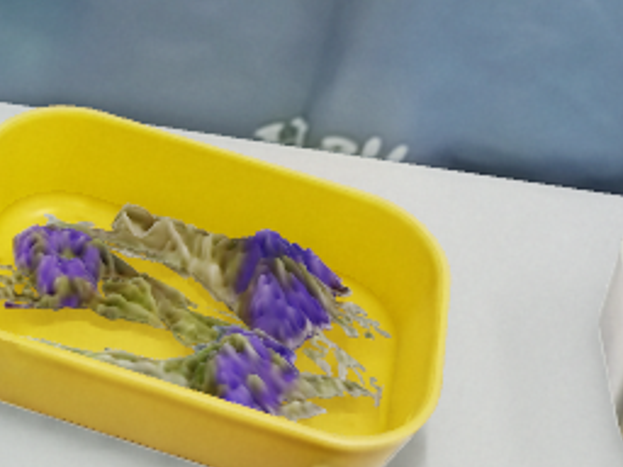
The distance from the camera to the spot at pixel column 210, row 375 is 55.9 cm.
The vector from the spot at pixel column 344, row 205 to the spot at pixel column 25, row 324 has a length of 17.6 cm.
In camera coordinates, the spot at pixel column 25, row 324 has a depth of 59.0 cm.
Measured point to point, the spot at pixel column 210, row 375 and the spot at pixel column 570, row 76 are 31.5 cm apart.
